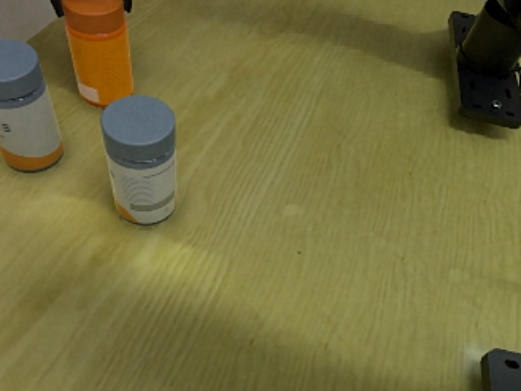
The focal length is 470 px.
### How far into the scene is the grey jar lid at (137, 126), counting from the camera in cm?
32 cm

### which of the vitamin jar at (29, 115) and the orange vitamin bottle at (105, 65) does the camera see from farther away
The orange vitamin bottle

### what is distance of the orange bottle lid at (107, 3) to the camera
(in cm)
39 cm

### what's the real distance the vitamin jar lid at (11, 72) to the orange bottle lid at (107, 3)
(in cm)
11 cm

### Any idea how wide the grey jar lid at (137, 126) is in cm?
5 cm

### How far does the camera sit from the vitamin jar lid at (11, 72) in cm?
33 cm

